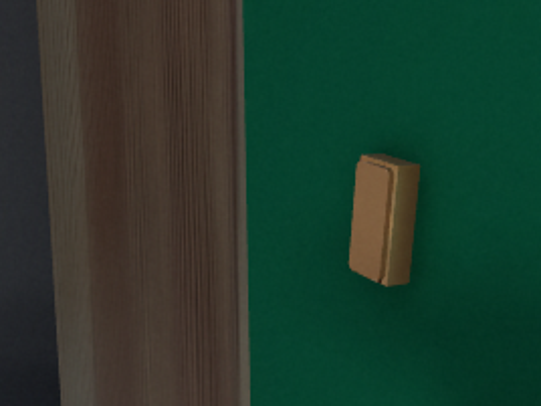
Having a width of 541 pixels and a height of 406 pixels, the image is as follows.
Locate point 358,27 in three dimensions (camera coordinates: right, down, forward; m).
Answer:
(0.024, -0.047, 0.266)

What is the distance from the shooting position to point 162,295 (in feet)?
1.337

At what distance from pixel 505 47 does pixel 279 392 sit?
0.477ft

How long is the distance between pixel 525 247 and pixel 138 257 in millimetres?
237

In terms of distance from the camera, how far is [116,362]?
0.456 meters

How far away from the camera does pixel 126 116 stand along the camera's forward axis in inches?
16.62

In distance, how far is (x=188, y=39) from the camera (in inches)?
14.55

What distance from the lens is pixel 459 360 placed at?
0.783ft

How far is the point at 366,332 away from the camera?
27.2 centimetres

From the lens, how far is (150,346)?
42.2 cm

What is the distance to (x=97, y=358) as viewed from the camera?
475 mm

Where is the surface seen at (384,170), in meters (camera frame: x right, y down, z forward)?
(0.029, -0.008, 0.245)

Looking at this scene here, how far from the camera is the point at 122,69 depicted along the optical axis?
0.421m

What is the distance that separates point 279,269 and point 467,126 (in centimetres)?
9.8

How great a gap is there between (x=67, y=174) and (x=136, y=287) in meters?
0.084

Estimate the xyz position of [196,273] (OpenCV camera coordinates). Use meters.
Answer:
(-0.028, 0.028, 0.380)
